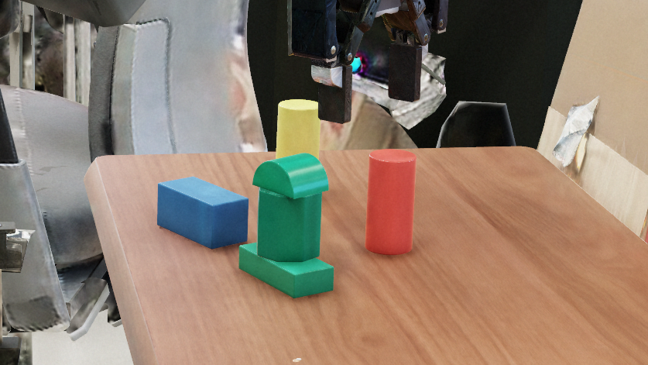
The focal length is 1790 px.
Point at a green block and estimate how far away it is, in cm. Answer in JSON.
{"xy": [269, 270], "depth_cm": 105.0}
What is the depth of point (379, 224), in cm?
111.2
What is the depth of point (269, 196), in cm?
104.3
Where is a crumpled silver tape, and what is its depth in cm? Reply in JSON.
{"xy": [570, 139], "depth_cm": 134.5}
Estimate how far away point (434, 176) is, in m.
1.295
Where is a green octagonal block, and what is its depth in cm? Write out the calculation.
Pixel: (283, 222)
Edge pixels: (257, 223), (320, 226)
Span in the image = sqrt((320 - 257)^2 + (226 - 223)^2) = 63 px
True span: about 3.7 cm
Distance = focal length * true span / span in the image = 1790 * 3.7 / 63 = 105.1 cm
